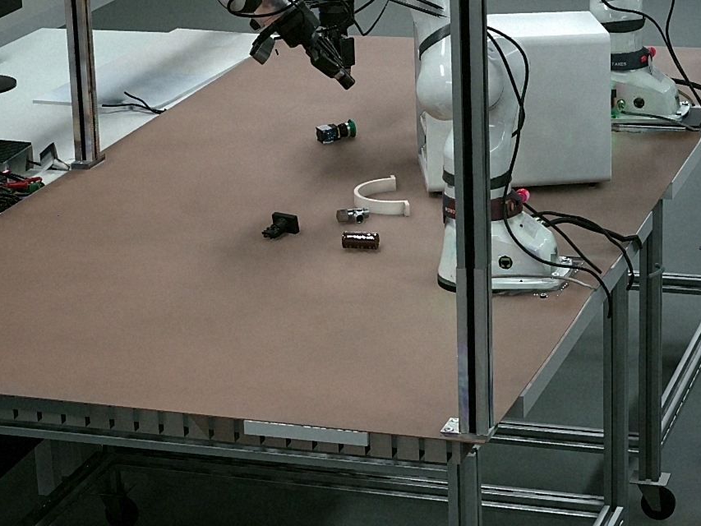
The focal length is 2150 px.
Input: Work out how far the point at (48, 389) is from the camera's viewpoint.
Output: 10.5 ft
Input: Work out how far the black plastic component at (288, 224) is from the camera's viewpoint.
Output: 12.8 ft
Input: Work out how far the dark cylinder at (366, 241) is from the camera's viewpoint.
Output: 12.4 ft
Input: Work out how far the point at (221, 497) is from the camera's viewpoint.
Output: 15.1 ft
